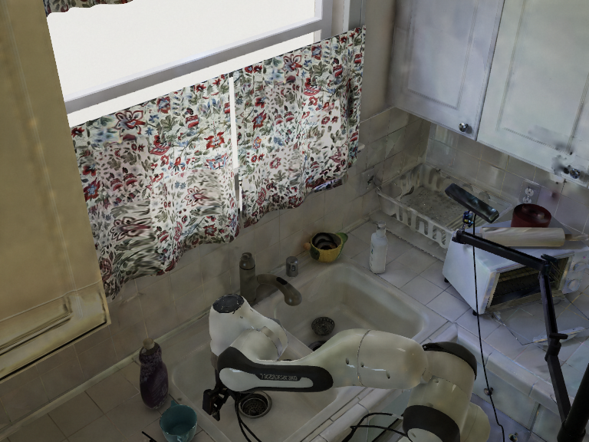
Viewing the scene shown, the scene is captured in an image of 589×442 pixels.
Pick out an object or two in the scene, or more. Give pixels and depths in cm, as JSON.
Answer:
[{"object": "cabinet door", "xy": [437, 77], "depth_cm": 210.9}, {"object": "white dish rack", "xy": [432, 187], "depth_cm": 266.6}, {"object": "purple soap bottle", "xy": [153, 370], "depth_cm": 173.2}, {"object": "white bottle", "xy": [380, 247], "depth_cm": 223.0}, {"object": "rolling pin", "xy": [521, 236], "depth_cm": 207.1}, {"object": "floral curtain", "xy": [297, 90], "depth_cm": 189.1}]

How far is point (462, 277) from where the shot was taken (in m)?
2.155

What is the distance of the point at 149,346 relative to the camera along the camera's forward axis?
169.8cm

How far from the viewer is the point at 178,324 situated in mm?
2061

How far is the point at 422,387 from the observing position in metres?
1.215

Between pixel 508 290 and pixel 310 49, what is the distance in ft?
3.412

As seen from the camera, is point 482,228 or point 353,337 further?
point 482,228

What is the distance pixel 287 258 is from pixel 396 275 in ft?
1.290

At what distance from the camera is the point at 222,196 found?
1.828 m

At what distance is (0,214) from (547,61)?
1.468 meters

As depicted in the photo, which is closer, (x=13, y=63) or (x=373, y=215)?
(x=13, y=63)

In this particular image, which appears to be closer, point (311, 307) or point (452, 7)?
point (452, 7)

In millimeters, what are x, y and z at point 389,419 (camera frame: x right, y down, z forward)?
(295, 612, 2000)

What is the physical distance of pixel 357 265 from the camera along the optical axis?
92.07 inches

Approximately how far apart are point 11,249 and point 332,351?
621mm

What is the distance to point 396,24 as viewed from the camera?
2.142 metres

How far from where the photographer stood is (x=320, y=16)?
1.979 metres

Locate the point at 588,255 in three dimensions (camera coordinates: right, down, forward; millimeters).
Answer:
(962, 112, 2117)
